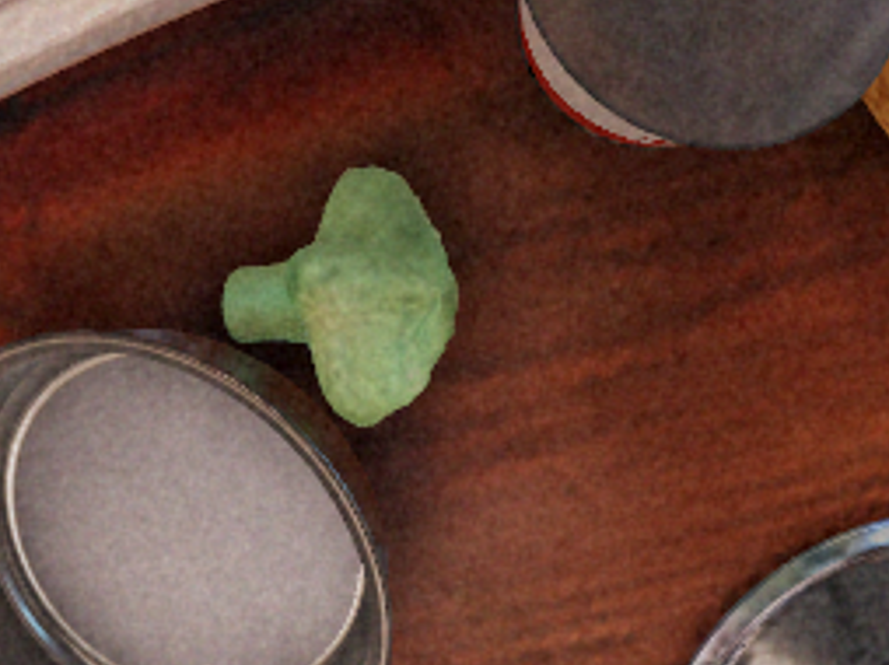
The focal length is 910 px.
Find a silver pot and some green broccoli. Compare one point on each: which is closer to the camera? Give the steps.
Silver pot: pixel (99, 470), depth ≈ 17.6 cm
Green broccoli: pixel (362, 274), depth ≈ 13.1 cm
Comparison: 13.1 < 17.6
Answer: green broccoli
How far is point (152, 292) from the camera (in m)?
0.169
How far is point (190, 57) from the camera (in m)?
0.159
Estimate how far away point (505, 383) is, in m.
0.162
